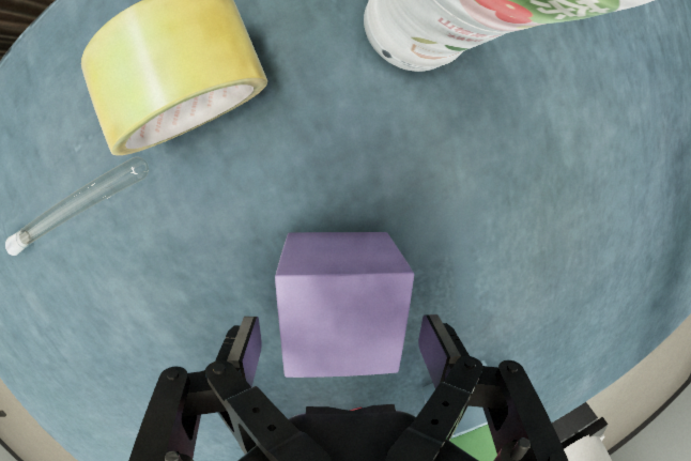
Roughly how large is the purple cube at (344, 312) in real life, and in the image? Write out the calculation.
True size ≈ 9.2 cm
Edge pixels: (344, 232), (344, 376)
Size in the image = 376 - 232 = 144 px
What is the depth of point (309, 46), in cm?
17.1
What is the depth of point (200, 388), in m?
0.106
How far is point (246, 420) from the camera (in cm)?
8.3
